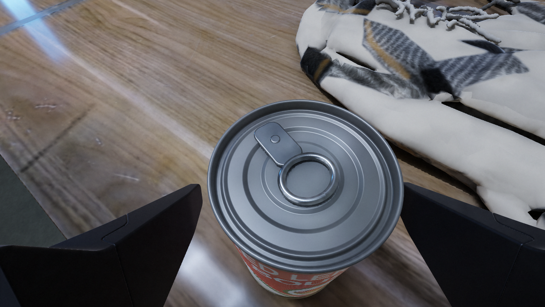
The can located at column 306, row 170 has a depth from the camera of 9.1 centimeters.
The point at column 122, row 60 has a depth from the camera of 28.9 centimeters.
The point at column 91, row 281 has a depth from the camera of 5.4 centimeters.
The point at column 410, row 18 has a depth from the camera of 25.3 centimeters.
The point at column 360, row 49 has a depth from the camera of 24.1 centimeters.
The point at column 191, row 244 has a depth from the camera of 17.2 centimeters.
